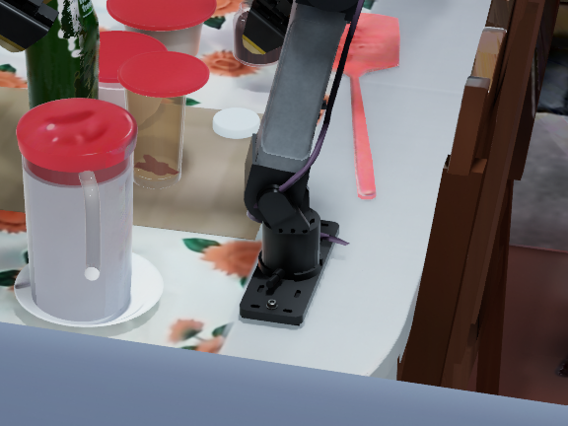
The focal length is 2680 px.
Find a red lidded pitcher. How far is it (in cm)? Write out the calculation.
Pixel: (70, 222)
Edge pixels: (27, 239), (132, 235)
Span in pixels = sqrt((132 - 27)^2 + (239 - 235)^2) = 105 px
Real span: about 10.9 cm
Depth = focal length * real span / span in pixels = 2680 * 10.9 / 105 = 278.2 cm
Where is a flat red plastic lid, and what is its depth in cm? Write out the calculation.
Pixel: (188, 71)
Edge pixels: (117, 74), (210, 74)
Span in pixels = 210 - 117 = 93 px
Real span: about 10.4 cm
Depth = focal length * real span / span in pixels = 2680 * 10.4 / 93 = 299.7 cm
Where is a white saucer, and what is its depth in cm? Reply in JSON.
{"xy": [149, 281], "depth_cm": 289.1}
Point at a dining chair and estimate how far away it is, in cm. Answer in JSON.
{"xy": [463, 237], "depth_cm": 283.8}
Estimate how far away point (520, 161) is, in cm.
375.3
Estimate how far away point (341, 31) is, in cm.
273.2
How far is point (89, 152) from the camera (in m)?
2.720
